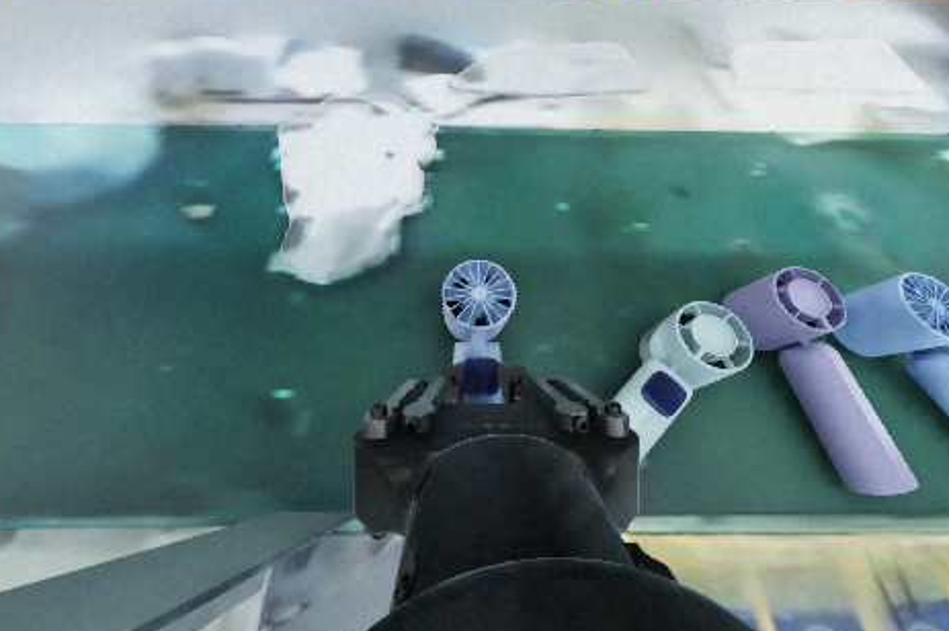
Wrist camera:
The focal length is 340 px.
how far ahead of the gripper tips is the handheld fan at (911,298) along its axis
Estimated 2.4 cm.
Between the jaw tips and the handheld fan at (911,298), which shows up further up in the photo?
The handheld fan at (911,298) is further up in the photo.
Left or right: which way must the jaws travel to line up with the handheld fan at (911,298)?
The handheld fan at (911,298)? right.
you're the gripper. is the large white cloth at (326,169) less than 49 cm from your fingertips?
Yes.
